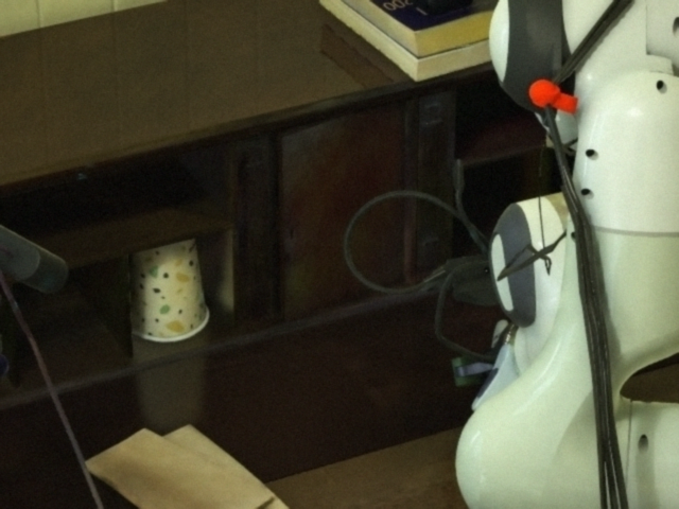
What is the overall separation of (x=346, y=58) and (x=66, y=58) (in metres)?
0.285

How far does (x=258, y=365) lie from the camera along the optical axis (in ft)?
8.941

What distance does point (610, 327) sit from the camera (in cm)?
196.3

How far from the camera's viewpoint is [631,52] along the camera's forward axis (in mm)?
1994

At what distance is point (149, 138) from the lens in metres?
2.604

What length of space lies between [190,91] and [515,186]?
43.2 cm

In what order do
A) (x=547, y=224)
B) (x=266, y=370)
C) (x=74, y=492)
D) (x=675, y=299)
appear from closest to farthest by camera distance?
(x=675, y=299) → (x=547, y=224) → (x=74, y=492) → (x=266, y=370)

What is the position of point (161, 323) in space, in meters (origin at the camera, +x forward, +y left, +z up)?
(2.742, 0.181, -0.071)

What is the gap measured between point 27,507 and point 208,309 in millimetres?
363

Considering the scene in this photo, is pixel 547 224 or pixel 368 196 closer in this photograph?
pixel 547 224

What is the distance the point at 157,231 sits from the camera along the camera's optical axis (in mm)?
2687

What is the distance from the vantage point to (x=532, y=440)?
6.534ft

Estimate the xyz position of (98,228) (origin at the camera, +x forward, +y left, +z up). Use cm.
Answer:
(269.1, 24.1, 2.6)

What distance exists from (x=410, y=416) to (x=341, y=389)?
0.267 ft

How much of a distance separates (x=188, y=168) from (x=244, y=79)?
0.132 metres

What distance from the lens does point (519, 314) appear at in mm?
2379

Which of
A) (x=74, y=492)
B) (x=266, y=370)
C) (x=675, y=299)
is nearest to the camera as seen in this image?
(x=675, y=299)

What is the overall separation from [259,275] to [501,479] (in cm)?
79.0

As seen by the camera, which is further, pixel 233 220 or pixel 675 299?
pixel 233 220

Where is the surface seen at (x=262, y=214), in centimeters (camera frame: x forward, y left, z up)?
(271.2, 7.7, 4.0)

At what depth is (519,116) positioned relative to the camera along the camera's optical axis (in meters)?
2.880

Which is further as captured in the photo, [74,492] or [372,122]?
[372,122]

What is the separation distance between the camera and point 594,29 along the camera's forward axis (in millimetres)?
1990
